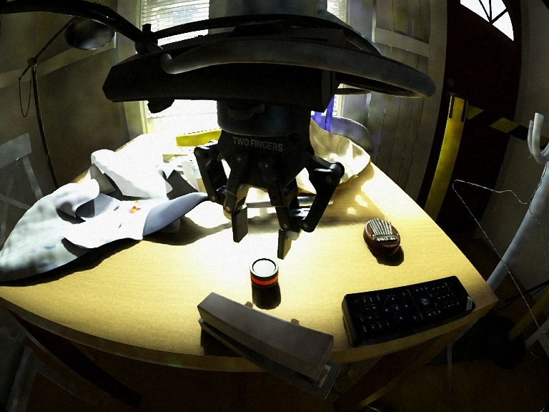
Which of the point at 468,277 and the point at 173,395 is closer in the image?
the point at 468,277

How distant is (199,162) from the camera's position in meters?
0.209

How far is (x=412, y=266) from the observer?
0.274 metres

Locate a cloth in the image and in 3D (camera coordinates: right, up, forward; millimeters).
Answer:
(59, 219), at (-386, -24, 291)

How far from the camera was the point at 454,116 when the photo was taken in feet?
1.864

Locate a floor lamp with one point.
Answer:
[96,38]

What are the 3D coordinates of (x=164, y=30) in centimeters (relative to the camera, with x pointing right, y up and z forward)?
(-5.5, 8.8, 8.4)

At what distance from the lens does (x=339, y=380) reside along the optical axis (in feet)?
2.362

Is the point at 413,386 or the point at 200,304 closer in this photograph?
the point at 200,304

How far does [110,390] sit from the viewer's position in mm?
432

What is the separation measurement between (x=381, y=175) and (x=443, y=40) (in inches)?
39.79

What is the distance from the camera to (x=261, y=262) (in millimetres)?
257

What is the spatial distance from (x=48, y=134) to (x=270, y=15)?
1647 mm

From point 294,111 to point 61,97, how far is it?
1479 mm

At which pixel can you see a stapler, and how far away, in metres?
(299, 347), 0.137 metres

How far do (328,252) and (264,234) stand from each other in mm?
95

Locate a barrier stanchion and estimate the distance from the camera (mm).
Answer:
[454,132], 586 mm

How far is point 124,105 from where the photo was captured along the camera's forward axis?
884mm

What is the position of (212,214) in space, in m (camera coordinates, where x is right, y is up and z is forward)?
(-0.102, -0.015, 0.374)

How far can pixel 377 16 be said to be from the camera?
0.741 metres
